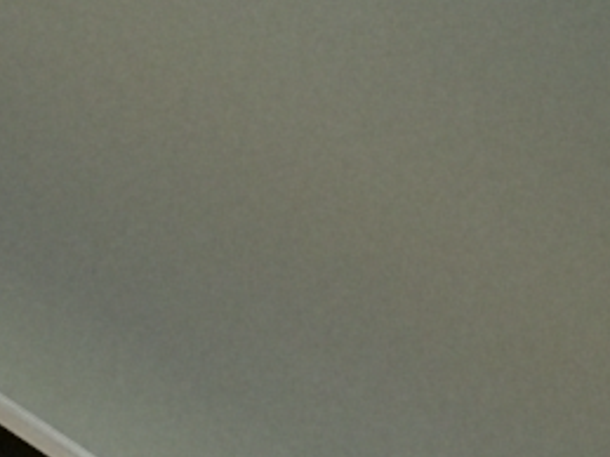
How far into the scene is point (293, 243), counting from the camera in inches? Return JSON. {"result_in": 9.5}
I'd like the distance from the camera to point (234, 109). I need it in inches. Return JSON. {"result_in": 9.9}
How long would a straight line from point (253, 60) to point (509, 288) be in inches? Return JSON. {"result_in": 2.3}
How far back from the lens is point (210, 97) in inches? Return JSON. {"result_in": 9.9}
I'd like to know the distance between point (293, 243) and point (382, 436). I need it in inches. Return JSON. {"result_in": 1.4}
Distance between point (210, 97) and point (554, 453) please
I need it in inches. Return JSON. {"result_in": 3.1}
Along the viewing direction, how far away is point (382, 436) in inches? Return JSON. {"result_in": 9.1}
